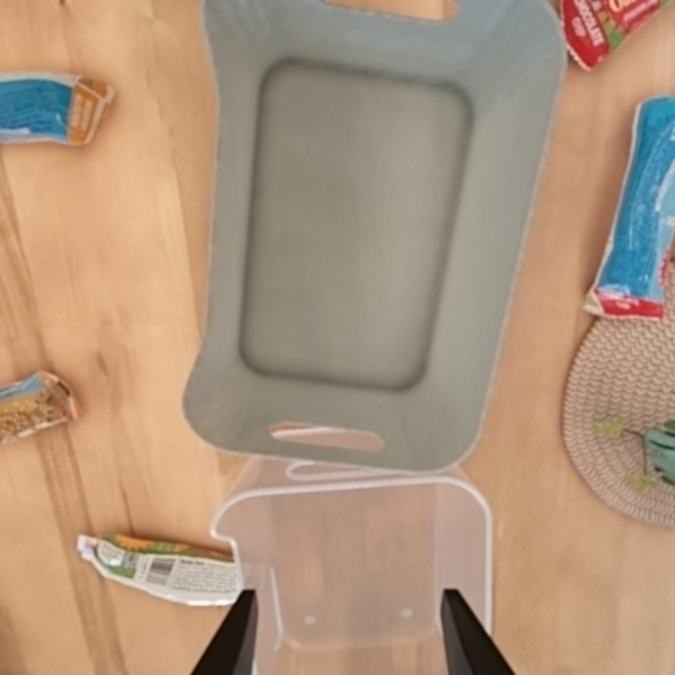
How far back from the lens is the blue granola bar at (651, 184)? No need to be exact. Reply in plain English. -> Roughly 9 inches from the viewpoint.
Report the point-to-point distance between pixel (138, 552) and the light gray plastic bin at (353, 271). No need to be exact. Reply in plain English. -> Best guess: 9 inches.
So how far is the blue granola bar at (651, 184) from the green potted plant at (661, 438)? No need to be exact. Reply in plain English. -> They're about 5 inches apart.
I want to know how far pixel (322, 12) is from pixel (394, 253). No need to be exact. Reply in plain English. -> Estimated: 5 inches.
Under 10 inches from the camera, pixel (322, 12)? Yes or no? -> yes
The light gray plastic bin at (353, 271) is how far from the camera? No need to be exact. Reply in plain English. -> Maybe 10 inches.
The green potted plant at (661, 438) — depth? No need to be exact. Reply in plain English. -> Maybe 9 inches.
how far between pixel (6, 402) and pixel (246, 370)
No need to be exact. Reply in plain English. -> About 6 inches, straight-line.
